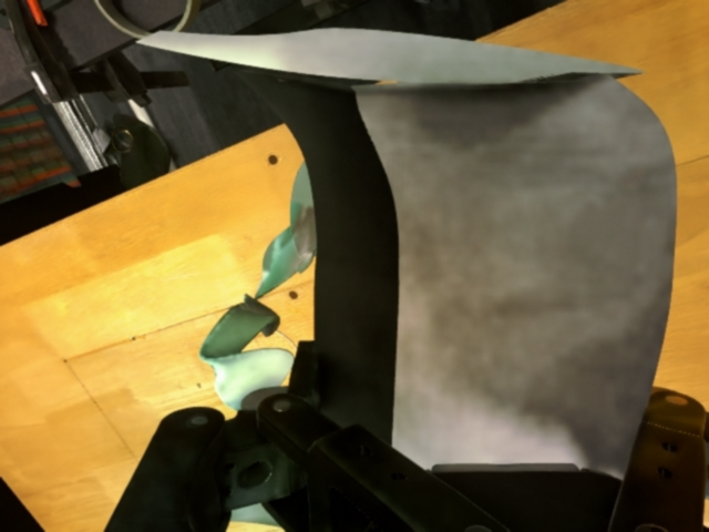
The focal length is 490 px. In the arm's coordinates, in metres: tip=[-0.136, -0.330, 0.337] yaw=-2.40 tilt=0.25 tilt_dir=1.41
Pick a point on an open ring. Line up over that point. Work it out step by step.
Open ring: at (119, 20)
Spot straight below the gripper: (439, 180)
Error right in the picture: about -0.270 m
Error up in the picture: about 0.120 m
Picture right, in the arm's axes = (cos(yaw), sin(yaw)) = (cos(-2.40), sin(-2.40)) = (-0.737, -0.675)
Picture up, in the arm's axes = (-sin(yaw), cos(yaw)) = (0.675, -0.737)
Move = error right * picture right + error up * picture up = -0.270 * (-0.737, -0.675) + 0.120 * (0.675, -0.737) = (0.280, 0.094) m
Target = tip + move = (-0.136, -0.330) + (0.280, 0.094) = (0.144, -0.236) m
Length of the move = sqrt(0.280^2 + 0.094^2) = 0.295 m
Lined up already (within 0.02 m)? 0.295 >= 0.02, so no
